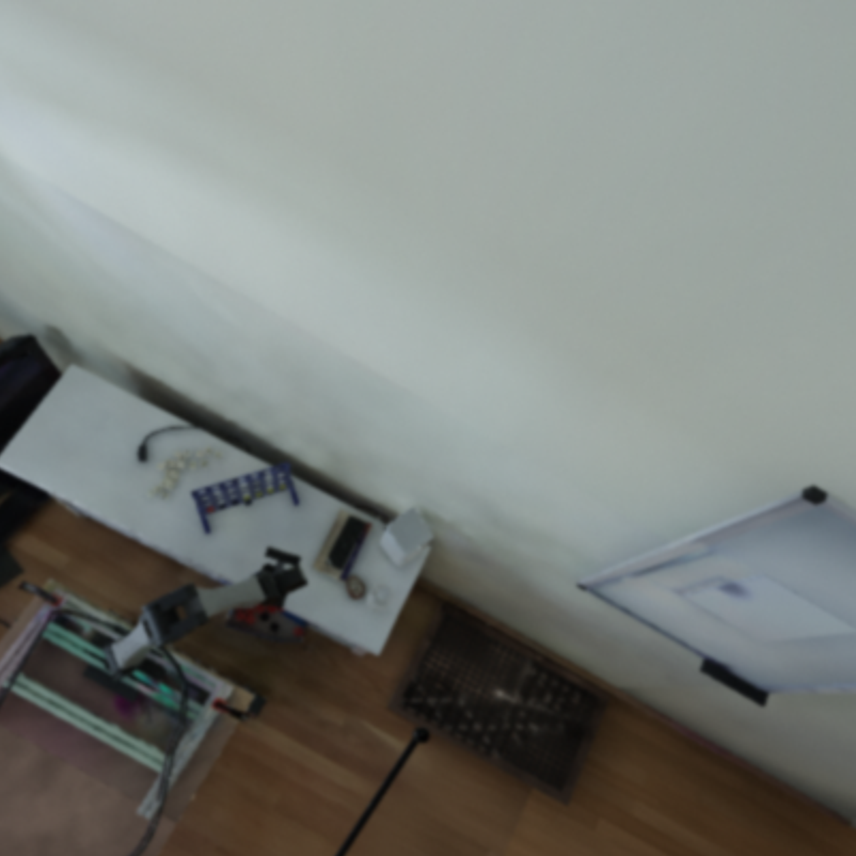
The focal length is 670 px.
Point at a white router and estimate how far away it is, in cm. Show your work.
Position in the image: (404, 536)
Edge pixels: (393, 521), (418, 553)
Apparent span = sqrt((418 - 393)^2 + (553 - 521)^2) = 41 px
True span: about 11.3 cm
Depth = focal length * true span / apparent span = 670 * 11.3 / 41 = 184.7 cm
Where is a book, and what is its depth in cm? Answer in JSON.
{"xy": [334, 536], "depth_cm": 200.1}
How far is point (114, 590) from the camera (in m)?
2.434
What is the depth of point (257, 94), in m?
0.845
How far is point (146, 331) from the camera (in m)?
1.769
